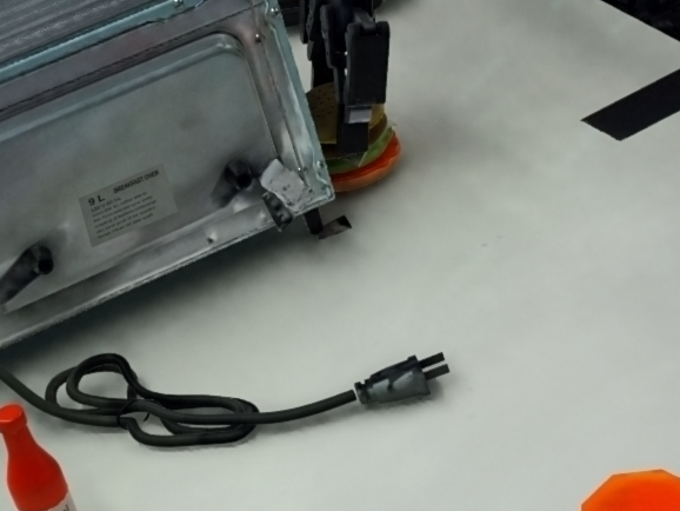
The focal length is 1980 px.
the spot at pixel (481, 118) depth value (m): 1.4
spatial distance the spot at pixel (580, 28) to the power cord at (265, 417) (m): 0.5
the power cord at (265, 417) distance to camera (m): 1.2
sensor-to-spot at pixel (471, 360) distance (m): 1.2
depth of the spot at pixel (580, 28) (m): 1.5
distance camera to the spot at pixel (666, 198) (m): 1.3
